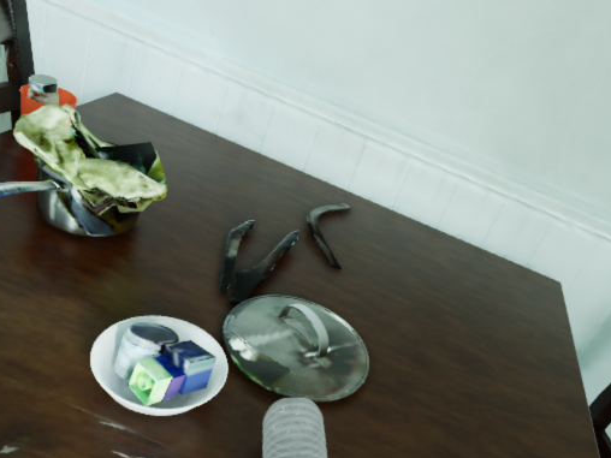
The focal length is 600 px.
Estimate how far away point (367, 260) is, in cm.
102.6
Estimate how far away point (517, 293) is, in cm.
111.7
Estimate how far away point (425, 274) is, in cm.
105.4
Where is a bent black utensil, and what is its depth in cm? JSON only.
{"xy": [318, 232], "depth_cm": 101.7}
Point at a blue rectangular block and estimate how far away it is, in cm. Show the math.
Location: (191, 358)
Endpoints: (183, 341), (203, 389)
Apparent size = sqrt((203 - 183)^2 + (389 - 341)^2) = 52 px
True size: about 5.6 cm
Depth = focal length * true size / apparent size = 600 * 5.6 / 52 = 64.6 cm
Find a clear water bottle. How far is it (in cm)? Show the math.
Location: (292, 418)
Endpoints: (262, 439), (325, 439)
Apparent size = 325 - 262 = 63 px
True size: about 6.1 cm
Depth = focal length * true size / apparent size = 600 * 6.1 / 63 = 58.1 cm
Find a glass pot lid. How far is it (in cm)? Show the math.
Location: (291, 351)
Endpoints: (228, 314), (363, 382)
Apparent size = sqrt((363 - 228)^2 + (382 - 314)^2) = 151 px
True size: about 18.8 cm
Depth = focal length * true size / apparent size = 600 * 18.8 / 151 = 74.7 cm
